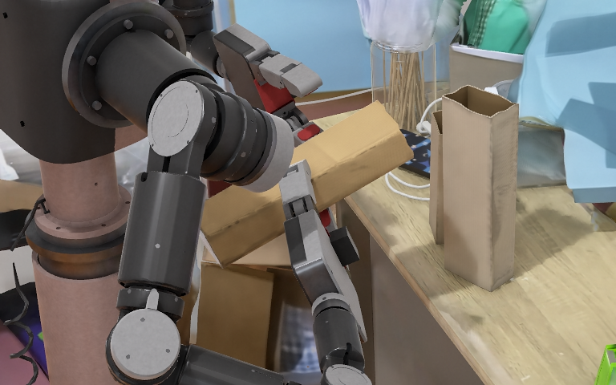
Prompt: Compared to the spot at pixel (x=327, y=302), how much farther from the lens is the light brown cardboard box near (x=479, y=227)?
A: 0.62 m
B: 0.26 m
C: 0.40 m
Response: C

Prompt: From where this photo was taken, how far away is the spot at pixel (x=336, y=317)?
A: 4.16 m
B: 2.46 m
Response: B

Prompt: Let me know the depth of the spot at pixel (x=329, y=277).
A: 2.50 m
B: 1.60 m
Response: A

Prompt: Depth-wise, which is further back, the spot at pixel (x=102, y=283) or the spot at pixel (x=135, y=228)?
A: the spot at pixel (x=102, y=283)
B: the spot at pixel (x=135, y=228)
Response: A

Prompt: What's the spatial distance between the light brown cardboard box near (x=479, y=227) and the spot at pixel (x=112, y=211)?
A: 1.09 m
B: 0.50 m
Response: B

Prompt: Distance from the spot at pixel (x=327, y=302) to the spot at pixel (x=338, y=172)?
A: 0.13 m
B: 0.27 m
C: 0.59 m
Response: B

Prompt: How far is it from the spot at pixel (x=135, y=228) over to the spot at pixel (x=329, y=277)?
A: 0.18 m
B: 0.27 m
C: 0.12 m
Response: B

